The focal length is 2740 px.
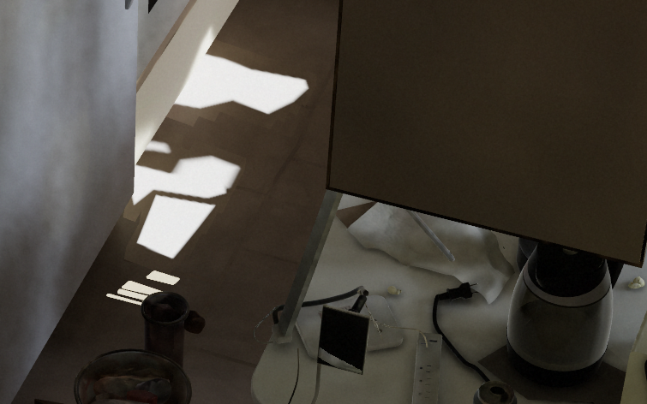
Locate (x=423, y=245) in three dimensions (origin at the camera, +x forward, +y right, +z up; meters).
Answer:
(4.487, 0.164, -0.071)

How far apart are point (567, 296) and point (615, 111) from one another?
604 millimetres

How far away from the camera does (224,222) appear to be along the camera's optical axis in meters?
5.652

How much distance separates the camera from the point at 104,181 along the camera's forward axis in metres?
5.339

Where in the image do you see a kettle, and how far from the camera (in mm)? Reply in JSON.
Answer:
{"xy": [578, 317], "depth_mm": 4172}

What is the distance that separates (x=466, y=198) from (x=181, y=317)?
107.1cm

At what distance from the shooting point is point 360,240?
4483mm

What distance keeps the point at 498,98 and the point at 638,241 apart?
11.31 inches

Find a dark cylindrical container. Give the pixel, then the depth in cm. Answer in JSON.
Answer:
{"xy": [164, 323], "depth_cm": 471.9}

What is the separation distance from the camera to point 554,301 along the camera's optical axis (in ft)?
13.655

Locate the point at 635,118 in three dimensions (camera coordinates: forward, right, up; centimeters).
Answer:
(360.8, 41.2, 11.0)

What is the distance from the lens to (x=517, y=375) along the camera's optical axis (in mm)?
4282

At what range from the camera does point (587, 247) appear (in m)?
3.772

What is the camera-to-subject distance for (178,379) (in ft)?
15.379

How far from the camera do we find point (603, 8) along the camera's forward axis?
3.513 meters

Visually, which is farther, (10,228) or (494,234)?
(10,228)

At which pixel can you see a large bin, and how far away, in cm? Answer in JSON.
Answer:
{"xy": [113, 384], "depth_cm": 466.3}

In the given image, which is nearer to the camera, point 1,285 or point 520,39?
point 520,39

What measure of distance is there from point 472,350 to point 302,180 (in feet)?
4.924

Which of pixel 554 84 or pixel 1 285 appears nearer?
pixel 554 84
